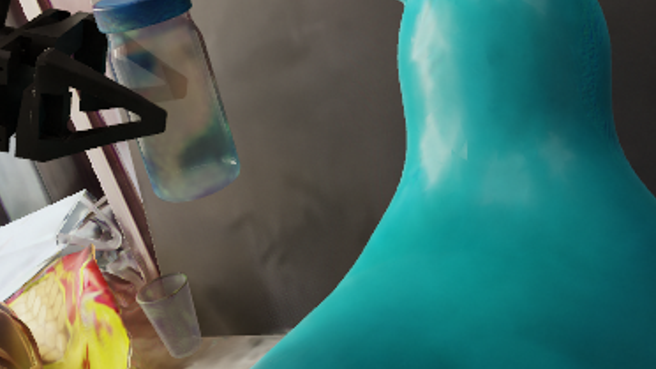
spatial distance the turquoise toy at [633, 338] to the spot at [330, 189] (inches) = 21
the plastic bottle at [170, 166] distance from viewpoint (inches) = 19
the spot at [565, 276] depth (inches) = 16
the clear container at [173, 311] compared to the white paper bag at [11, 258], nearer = clear container
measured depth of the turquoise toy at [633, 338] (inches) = 15
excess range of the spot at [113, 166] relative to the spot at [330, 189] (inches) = 9
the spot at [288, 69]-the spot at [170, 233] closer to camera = spot at [288, 69]
